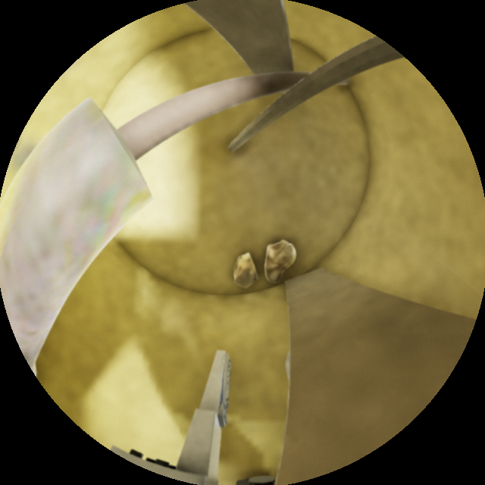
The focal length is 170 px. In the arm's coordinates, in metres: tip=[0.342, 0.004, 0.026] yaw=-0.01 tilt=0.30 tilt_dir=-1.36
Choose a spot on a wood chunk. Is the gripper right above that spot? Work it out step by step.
Wood chunk: at (245, 269)
Going straight down, the gripper lands at: (246, 278)
Error right in the image ≈ 0.000 m
Error up in the image ≈ 0.008 m
Image right, in the arm's axes = (cos(yaw), sin(yaw)) = (cos(-0.01), sin(-0.01)) = (1.000, -0.010)
Image up, in the arm's axes = (-sin(yaw), cos(yaw)) = (0.010, 1.000)
Move = error right × image right + error up × image up = 0.000 × (1.000, -0.010) + 0.008 × (0.010, 1.000) = (0.000, 0.008) m
New position = tip + move = (0.342, 0.004) + (0.000, 0.008) = (0.342, 0.012) m
Distance to move = √(0.000² + 0.008²) = 0.008 m
Lined up (within 0.02 m)? 0.008 < 0.02, so yes
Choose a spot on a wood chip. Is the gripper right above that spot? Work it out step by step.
Wood chip: at (283, 260)
Going straight down, the gripper lands at: (246, 278)
Error right in the image ≈ 0.031 m
Error up in the image ≈ 0.018 m
Image right, in the arm's axes = (cos(yaw), sin(yaw)) = (cos(-0.01), sin(-0.01)) = (1.000, -0.010)
Image up, in the arm's axes = (-sin(yaw), cos(yaw)) = (0.010, 1.000)
Move = error right × image right + error up × image up = 0.031 × (1.000, -0.010) + 0.018 × (0.010, 1.000) = (0.031, 0.018) m
New position = tip + move = (0.342, 0.004) + (0.031, 0.018) = (0.373, 0.022) m
Distance to move = √(0.031² + 0.018²) = 0.036 m
Lined up (within 0.02 m)? 0.036 ≥ 0.02, so no
